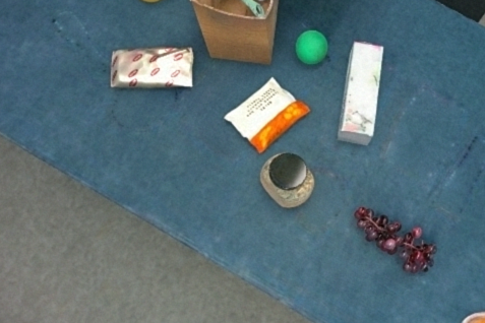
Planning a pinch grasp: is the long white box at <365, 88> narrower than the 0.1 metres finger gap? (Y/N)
Y

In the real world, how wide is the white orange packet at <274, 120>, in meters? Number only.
0.127

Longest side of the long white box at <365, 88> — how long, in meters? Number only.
0.201

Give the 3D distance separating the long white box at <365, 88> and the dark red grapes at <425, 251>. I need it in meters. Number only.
0.324

